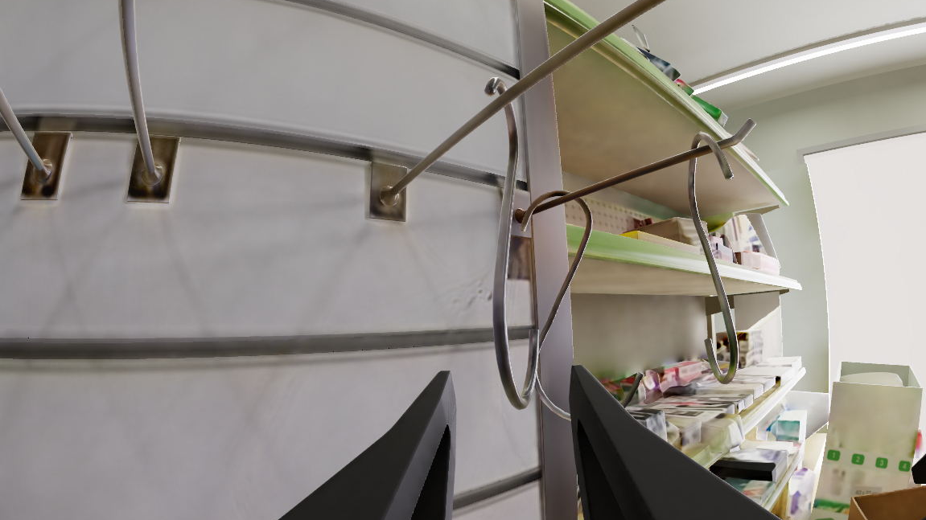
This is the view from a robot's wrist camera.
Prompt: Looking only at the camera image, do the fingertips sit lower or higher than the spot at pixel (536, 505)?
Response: higher

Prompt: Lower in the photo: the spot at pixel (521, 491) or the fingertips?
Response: the spot at pixel (521, 491)

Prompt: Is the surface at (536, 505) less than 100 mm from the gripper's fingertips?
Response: nope

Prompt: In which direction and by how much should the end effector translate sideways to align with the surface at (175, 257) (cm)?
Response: left: 14.9 cm

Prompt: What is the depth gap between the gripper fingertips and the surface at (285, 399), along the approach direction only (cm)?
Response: roughly 4.0 cm

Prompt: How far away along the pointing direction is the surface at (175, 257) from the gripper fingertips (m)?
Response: roughly 0.051 m

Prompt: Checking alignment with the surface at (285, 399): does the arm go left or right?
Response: left

